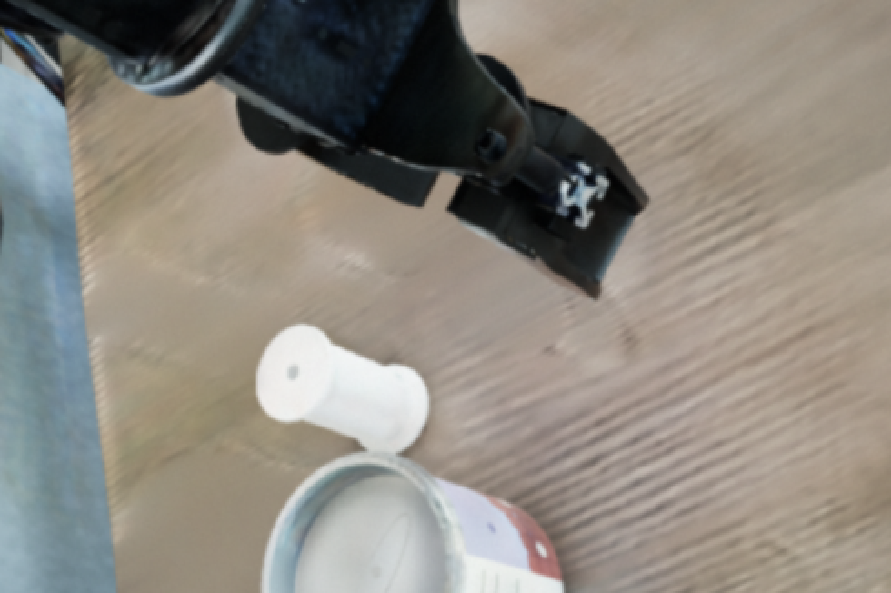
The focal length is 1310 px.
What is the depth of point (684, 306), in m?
0.37
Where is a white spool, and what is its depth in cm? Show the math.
Position in the image: (355, 397)
Endpoints: (262, 359), (421, 427)
Span in the image = sqrt((421 - 262)**2 + (427 - 359)**2) = 173 px
True span ~ 5.7 cm
Distance = focal length * true span / span in the image = 1310 * 5.7 / 173 = 43.2 cm
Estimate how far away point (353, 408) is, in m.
0.40
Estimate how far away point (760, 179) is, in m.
0.37
